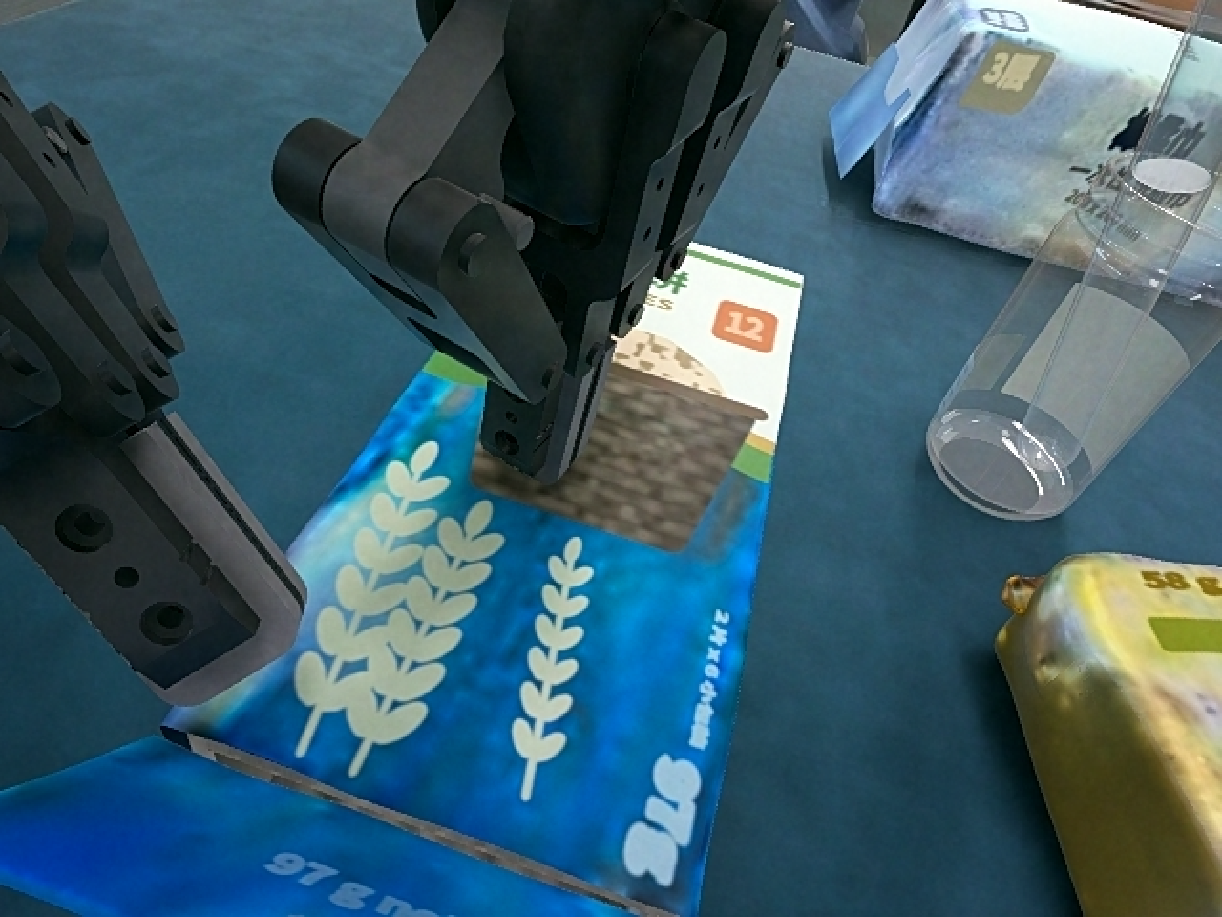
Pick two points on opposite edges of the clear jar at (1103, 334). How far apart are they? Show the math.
True span ~ 10.8 cm
Endpoints: (988, 513), (1179, 217)
Apparent span = sqrt((1179 - 988)**2 + (513 - 217)**2) = 352 px
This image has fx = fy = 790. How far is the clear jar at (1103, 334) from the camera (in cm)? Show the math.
Distance = focal length * true span / apparent span = 790 * 10.8 / 352 = 24.2 cm
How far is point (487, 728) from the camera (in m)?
0.144
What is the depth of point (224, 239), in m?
0.317
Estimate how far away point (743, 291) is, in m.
0.262
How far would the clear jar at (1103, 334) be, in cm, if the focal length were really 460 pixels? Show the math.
Distance = focal length * true span / apparent span = 460 * 10.8 / 352 = 14.1 cm
